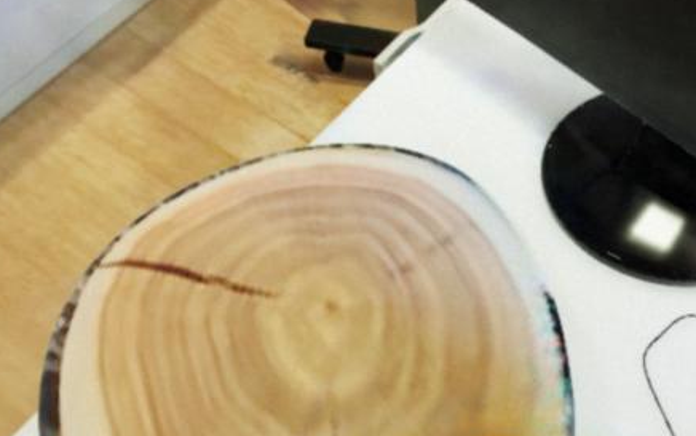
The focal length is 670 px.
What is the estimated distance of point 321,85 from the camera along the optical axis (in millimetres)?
1673

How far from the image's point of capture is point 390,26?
5.739 ft

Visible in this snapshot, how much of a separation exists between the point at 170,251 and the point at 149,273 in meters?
0.02

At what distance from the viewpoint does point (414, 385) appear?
42.2 cm

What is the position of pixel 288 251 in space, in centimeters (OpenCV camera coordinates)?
(-4.1, 2.5, 48.8)

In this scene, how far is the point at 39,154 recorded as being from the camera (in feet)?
5.52

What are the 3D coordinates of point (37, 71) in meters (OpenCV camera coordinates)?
(-0.763, -0.362, 1.775)

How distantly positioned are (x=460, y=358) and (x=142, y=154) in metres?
1.35

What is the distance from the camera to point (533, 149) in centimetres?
59.2

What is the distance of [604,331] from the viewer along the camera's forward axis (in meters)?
0.49

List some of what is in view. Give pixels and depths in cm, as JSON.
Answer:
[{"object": "wood slice", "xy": [406, 409], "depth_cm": 41.5}]

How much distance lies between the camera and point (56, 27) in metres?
1.76

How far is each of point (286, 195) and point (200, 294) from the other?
0.10 metres

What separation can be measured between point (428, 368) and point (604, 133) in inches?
11.15

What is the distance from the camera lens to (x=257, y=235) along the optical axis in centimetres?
49.8
